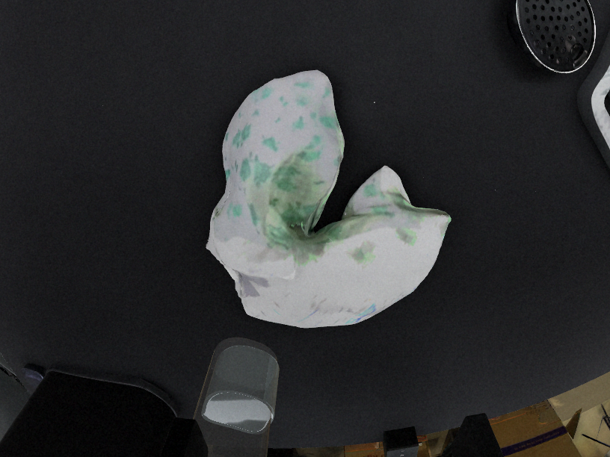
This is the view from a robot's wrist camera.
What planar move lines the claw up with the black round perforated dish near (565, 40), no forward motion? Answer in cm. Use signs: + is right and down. (19.6, -16.0)
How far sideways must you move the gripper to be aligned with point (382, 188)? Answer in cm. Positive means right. 4.4
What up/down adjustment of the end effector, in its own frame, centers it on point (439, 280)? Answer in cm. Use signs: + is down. 7.3
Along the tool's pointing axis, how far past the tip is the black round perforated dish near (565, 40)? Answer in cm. 15.7
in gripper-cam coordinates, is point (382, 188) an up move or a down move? up
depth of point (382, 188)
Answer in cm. 25.0
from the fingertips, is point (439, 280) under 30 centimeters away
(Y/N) Y.
